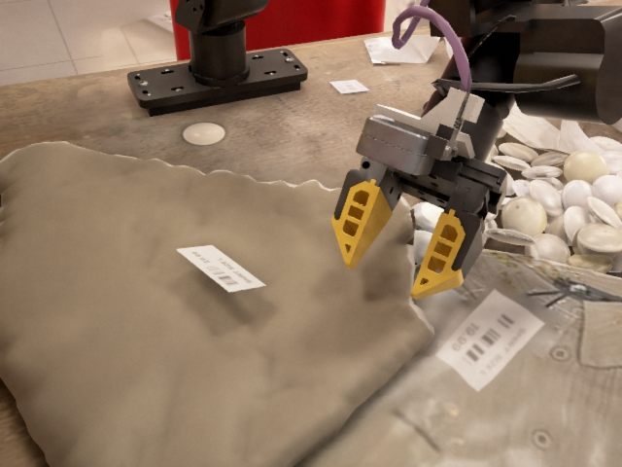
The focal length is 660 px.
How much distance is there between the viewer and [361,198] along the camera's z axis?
1.575 ft

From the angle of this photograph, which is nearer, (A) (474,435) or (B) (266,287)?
(A) (474,435)

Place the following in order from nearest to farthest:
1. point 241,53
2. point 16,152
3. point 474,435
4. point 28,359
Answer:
point 474,435, point 28,359, point 16,152, point 241,53

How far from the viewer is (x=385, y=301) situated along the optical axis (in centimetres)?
49.2

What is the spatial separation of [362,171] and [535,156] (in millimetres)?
295

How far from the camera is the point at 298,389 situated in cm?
43.5

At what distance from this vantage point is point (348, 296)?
0.502 metres

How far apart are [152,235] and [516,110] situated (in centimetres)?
44.1

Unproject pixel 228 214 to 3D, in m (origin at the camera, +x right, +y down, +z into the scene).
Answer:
(-0.070, -0.016, 0.563)

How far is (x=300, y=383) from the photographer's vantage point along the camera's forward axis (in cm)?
44.2

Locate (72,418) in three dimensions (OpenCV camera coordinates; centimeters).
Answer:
(-14.8, 11.5, 41.2)

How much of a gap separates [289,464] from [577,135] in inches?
18.81

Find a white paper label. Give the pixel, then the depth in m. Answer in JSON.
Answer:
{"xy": [353, 85], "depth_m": 0.798}

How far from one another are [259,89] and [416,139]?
0.405 m

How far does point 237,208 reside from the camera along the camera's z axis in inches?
22.38

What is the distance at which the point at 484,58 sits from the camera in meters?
0.467

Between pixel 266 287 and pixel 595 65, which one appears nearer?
pixel 595 65

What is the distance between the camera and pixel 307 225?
56.5cm
